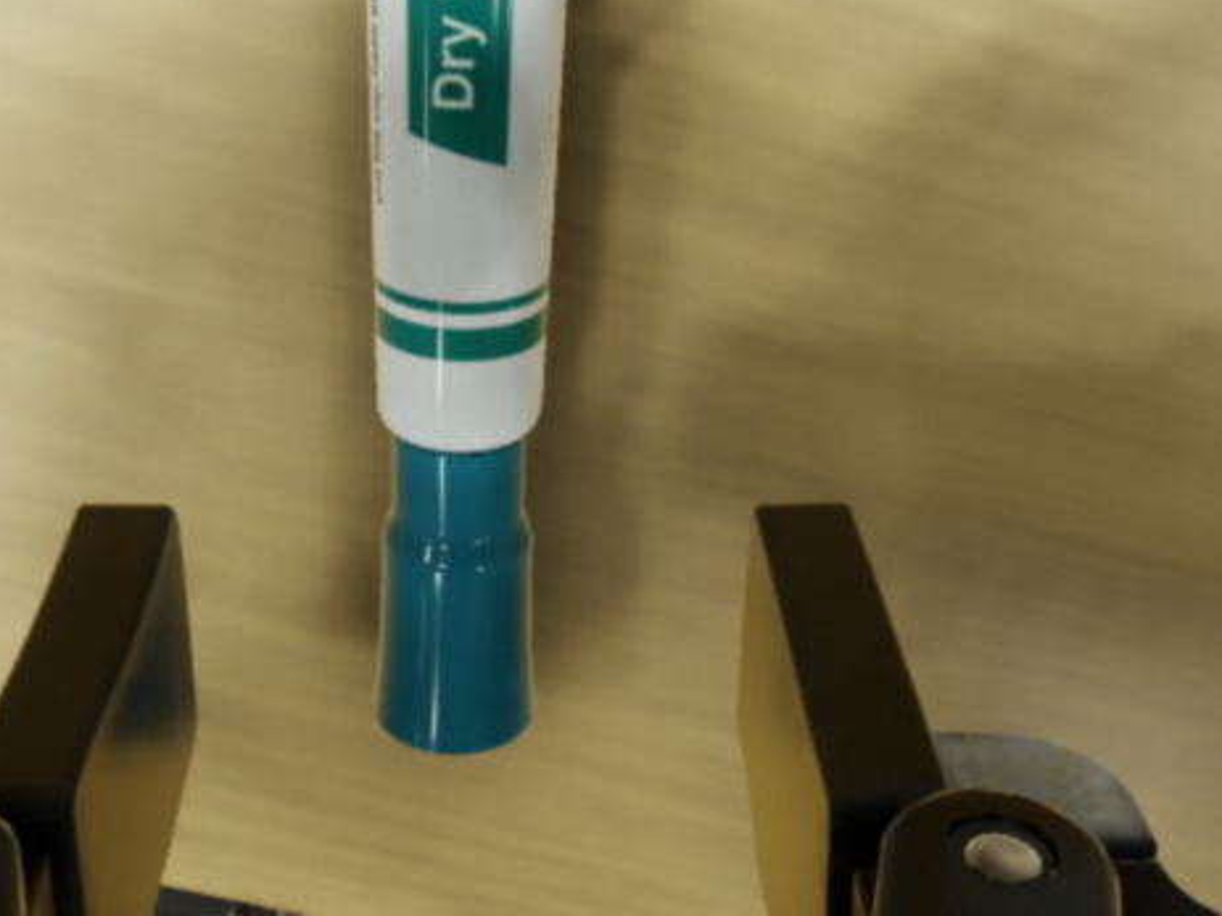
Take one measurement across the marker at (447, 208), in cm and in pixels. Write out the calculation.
Actual size ≈ 1.7 cm
Edges: (372, 208), (553, 208)
Size in the image = 553 - 372 = 181 px
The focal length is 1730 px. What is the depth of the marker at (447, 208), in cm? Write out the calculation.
Distance from the camera = focal length × actual size / size in the image = 1730 × 1.7 / 181 = 16.2 cm
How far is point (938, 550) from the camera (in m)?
0.196
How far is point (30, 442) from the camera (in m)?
0.189
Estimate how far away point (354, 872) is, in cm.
21.7
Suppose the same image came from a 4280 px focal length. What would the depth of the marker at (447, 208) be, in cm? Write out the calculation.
Distance from the camera = focal length × actual size / size in the image = 4280 × 1.7 / 181 = 40.2 cm
